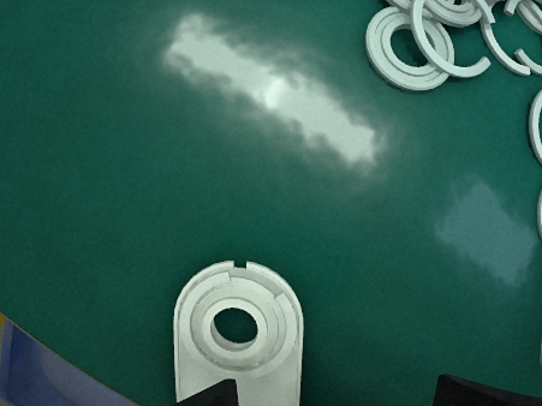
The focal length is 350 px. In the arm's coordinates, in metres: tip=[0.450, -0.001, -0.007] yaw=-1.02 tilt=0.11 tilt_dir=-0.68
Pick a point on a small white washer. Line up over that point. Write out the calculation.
Small white washer: pixel (404, 72)
Spot straight below the gripper: (313, 325)
Error right in the picture ≈ 0.037 m
Error up in the picture ≈ 0.110 m
Picture right, in the arm's axes = (cos(yaw), sin(yaw)) = (cos(-1.02), sin(-1.02)) = (0.523, -0.852)
Picture up, in the arm's axes = (-sin(yaw), cos(yaw)) = (0.852, 0.523)
Move = error right * picture right + error up * picture up = 0.037 * (0.523, -0.852) + 0.110 * (0.852, 0.523) = (0.113, 0.026) m
New position = tip + move = (0.450, -0.001) + (0.113, 0.026) = (0.563, 0.025) m
Distance to move = sqrt(0.113^2 + 0.026^2) = 0.116 m
Lined up already (within 0.02 m)? 0.116 >= 0.02, so no
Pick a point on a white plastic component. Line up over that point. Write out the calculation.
White plastic component: pixel (263, 297)
Spot straight below the gripper: (313, 325)
Error right in the picture ≈ -0.021 m
Error up in the picture ≈ 0.015 m
Picture right, in the arm's axes = (cos(yaw), sin(yaw)) = (cos(-1.02), sin(-1.02)) = (0.523, -0.852)
Picture up, in the arm's axes = (-sin(yaw), cos(yaw)) = (0.852, 0.523)
Move = error right * picture right + error up * picture up = -0.021 * (0.523, -0.852) + 0.015 * (0.852, 0.523) = (0.002, 0.026) m
New position = tip + move = (0.450, -0.001) + (0.002, 0.026) = (0.452, 0.025) m
Distance to move = sqrt(0.002^2 + 0.026^2) = 0.026 m
Lined up already (within 0.02 m)? 0.026 >= 0.02, so no
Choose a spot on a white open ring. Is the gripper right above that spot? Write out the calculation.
White open ring: pixel (430, 54)
Spot straight below the gripper: (313, 325)
Error right in the picture ≈ 0.048 m
Error up in the picture ≈ 0.118 m
Picture right, in the arm's axes = (cos(yaw), sin(yaw)) = (cos(-1.02), sin(-1.02)) = (0.523, -0.852)
Picture up, in the arm's axes = (-sin(yaw), cos(yaw)) = (0.852, 0.523)
Move = error right * picture right + error up * picture up = 0.048 * (0.523, -0.852) + 0.118 * (0.852, 0.523) = (0.126, 0.021) m
New position = tip + move = (0.450, -0.001) + (0.126, 0.021) = (0.576, 0.020) m
Distance to move = sqrt(0.126^2 + 0.021^2) = 0.128 m
Lined up (within 0.02 m)? 0.128 >= 0.02, so no
